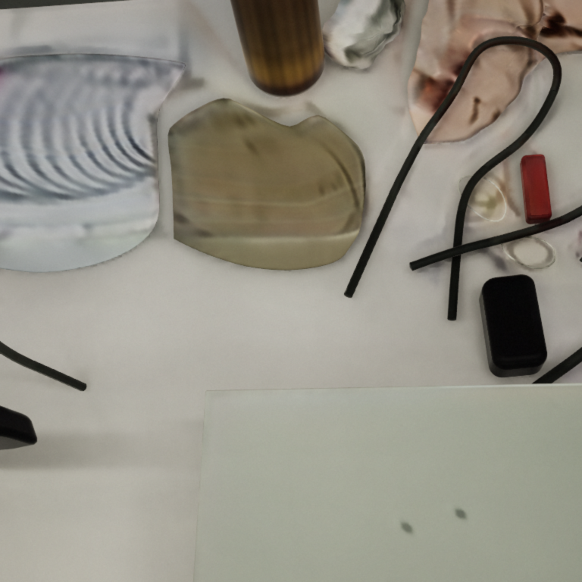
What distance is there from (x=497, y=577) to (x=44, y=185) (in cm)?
50.3

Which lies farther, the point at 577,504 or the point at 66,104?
the point at 66,104

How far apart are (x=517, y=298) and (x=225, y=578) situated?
0.986 ft

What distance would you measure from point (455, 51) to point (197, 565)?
19.64 inches

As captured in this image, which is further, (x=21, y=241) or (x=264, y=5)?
(x=21, y=241)

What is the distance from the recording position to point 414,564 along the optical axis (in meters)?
0.449

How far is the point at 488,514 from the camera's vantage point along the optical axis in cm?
45.6

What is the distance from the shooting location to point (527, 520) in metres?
0.452

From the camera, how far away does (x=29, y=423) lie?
1.690ft

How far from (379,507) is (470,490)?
52mm

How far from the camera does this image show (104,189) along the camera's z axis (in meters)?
0.718

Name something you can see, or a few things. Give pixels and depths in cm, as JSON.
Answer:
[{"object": "black case", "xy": [503, 344], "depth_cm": 60.0}, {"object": "small red block", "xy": [539, 192], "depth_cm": 66.7}]

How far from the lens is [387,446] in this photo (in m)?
0.478

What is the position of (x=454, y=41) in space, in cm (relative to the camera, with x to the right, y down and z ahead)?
(14.7, -22.4, 74.0)

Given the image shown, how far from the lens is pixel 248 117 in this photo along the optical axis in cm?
73.1

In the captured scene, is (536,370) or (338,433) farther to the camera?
(536,370)

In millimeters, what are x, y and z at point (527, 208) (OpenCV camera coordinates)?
(190, -67, 662)

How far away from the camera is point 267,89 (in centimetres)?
74.6
